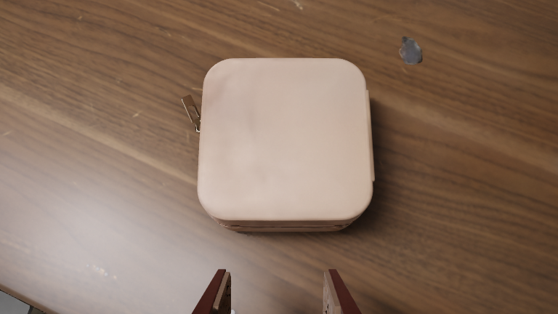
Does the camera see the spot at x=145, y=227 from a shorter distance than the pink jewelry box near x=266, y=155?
No.
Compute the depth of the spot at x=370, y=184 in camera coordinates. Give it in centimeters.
24.4 centimeters.
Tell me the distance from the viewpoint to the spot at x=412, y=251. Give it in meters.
0.283 meters.
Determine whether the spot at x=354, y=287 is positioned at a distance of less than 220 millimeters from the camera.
No.
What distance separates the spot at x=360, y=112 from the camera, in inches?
10.1 inches.
